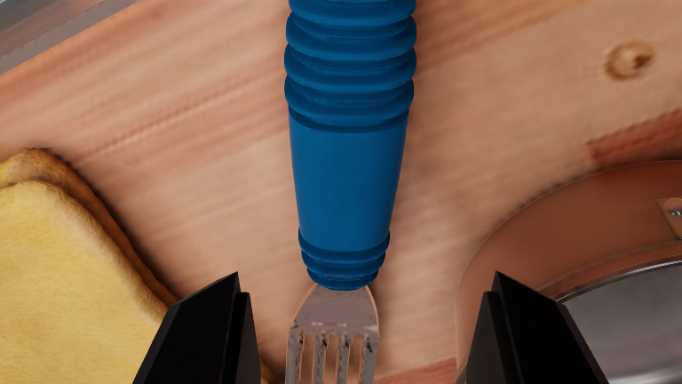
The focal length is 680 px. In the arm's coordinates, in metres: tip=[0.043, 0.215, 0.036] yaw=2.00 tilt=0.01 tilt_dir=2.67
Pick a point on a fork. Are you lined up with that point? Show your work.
Fork: pixel (336, 100)
Going straight down, the gripper lands at: (358, 174)
Gap right in the image ≈ -0.003 m
Gap up in the image ≈ 0.017 m
Image right, in the arm's axes = (cos(yaw), sin(yaw)) = (cos(2.00), sin(2.00)) = (-0.416, 0.909)
Image up, in the arm's axes = (-sin(yaw), cos(yaw)) = (-0.909, -0.416)
Move = gap right * image right + gap up * image up = -0.003 * (-0.416, 0.909) + 0.017 * (-0.909, -0.416) = (-0.014, -0.010) m
Goal = tip + move = (0.043, 0.215) + (-0.014, -0.010) = (0.029, 0.205) m
Distance to move = sqrt((-0.014)^2 + (-0.010)^2) = 0.017 m
Lined up (within 0.02 m)? 0.017 < 0.02, so yes
